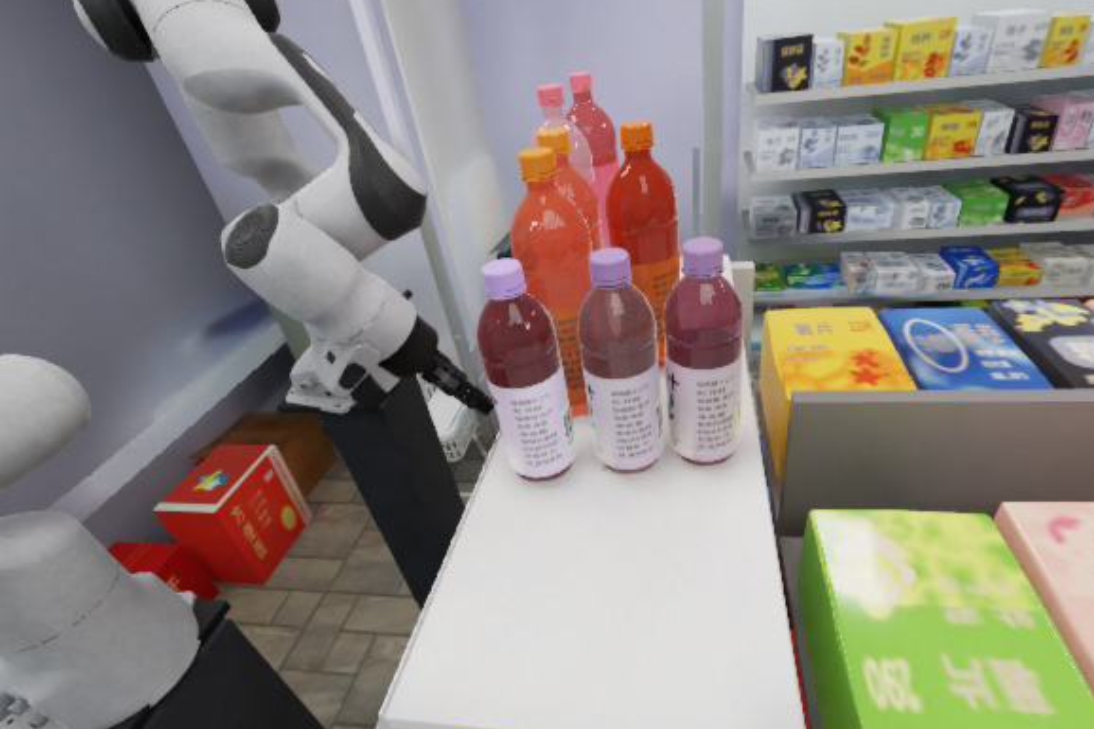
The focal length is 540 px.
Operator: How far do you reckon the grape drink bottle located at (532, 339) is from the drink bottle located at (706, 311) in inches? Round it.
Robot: About 5 in.
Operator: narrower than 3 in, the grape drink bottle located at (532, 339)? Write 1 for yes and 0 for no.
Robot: 1
